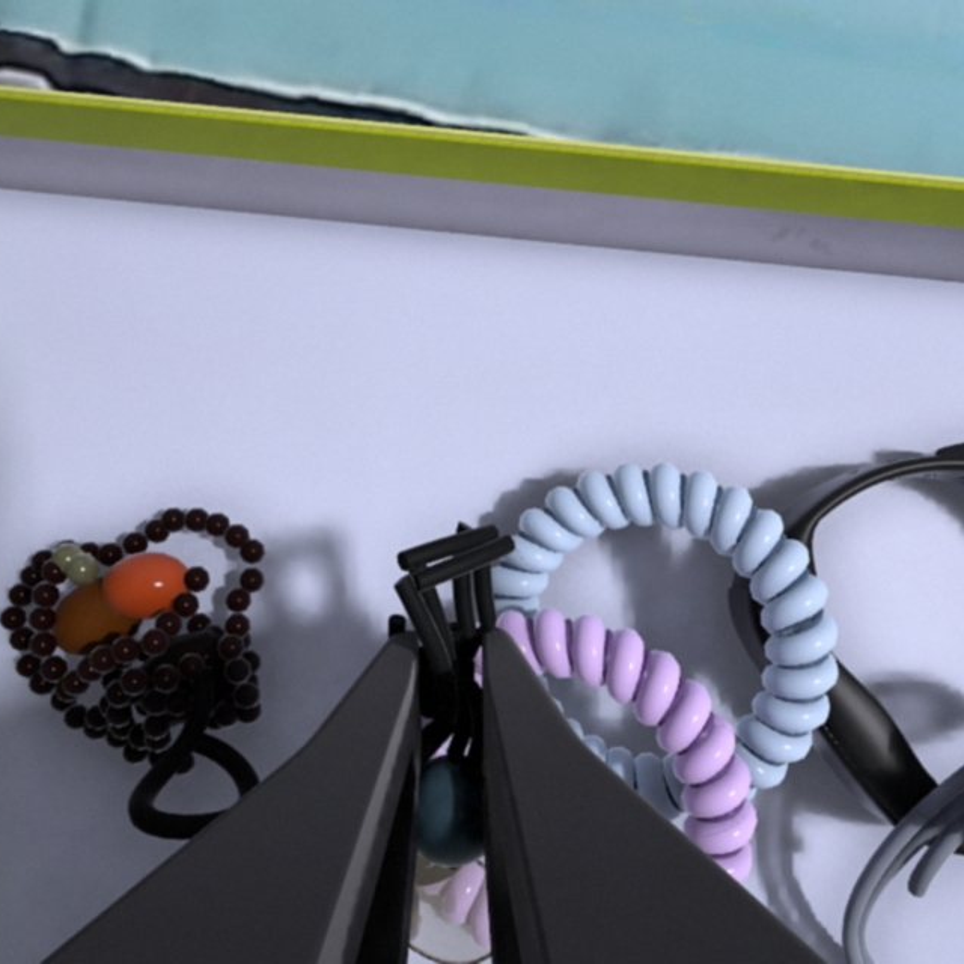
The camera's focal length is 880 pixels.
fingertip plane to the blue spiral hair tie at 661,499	19mm
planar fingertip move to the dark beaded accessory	36mm to the left, then 14mm down
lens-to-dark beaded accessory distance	132mm
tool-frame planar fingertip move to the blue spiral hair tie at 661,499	30mm to the right, then 14mm up
